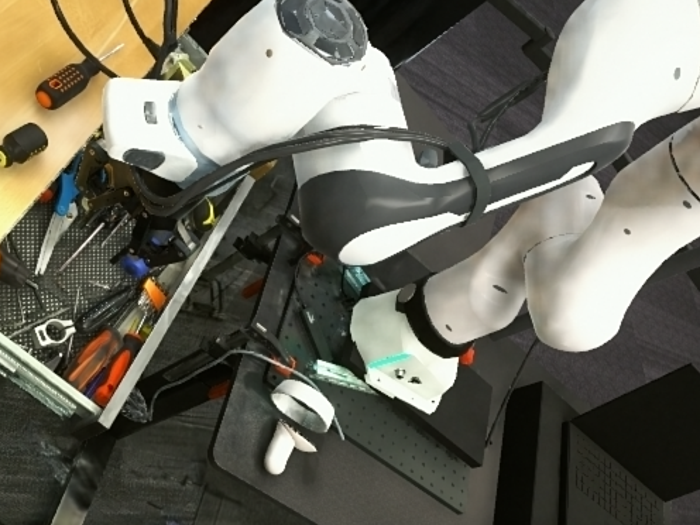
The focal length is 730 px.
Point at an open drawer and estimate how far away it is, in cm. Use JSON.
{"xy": [98, 418], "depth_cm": 82.5}
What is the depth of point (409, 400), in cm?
117.6
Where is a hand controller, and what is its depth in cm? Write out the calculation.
Location: (309, 422)
Opposite edges: (276, 386), (331, 423)
Apparent size = sqrt((331 - 276)^2 + (423 - 386)^2) = 66 px
True size ≈ 9.2 cm
Depth = focal length * true size / apparent size = 730 * 9.2 / 66 = 101.8 cm
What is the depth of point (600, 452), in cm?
142.8
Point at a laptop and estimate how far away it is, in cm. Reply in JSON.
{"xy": [613, 463], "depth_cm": 144.5}
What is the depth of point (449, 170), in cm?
54.6
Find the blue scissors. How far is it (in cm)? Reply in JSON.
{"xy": [54, 229], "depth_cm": 91.5}
